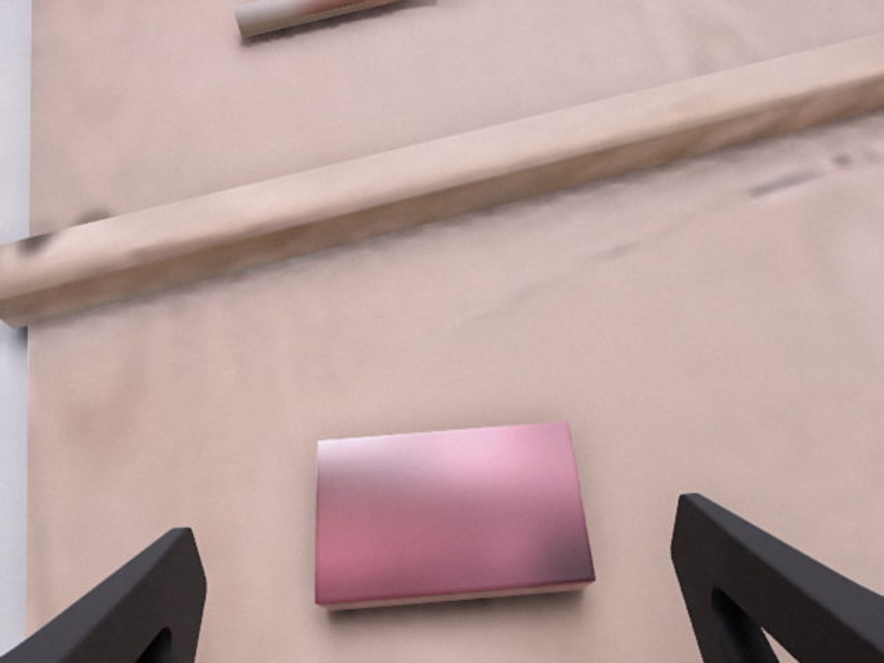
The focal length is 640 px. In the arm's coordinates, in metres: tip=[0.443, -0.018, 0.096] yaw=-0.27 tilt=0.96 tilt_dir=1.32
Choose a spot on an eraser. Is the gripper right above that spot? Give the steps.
Eraser: pixel (442, 507)
Spot straight below the gripper: (443, 562)
Offset right in the picture: about 0.001 m
Offset up in the picture: about 0.011 m
Picture right, in the arm's axes = (cos(yaw), sin(yaw)) = (cos(-0.27), sin(-0.27)) = (0.964, -0.267)
Picture up, in the arm's axes = (-sin(yaw), cos(yaw)) = (0.267, 0.964)
Move = offset right * picture right + offset up * picture up = 0.001 * (0.964, -0.267) + 0.011 * (0.267, 0.964) = (0.004, 0.010) m
Goal = tip + move = (0.443, -0.018) + (0.004, 0.010) = (0.447, -0.008) m
Distance to move = sqrt(0.004^2 + 0.010^2) = 0.011 m
Lined up (within 0.02 m)? 0.011 < 0.02, so yes
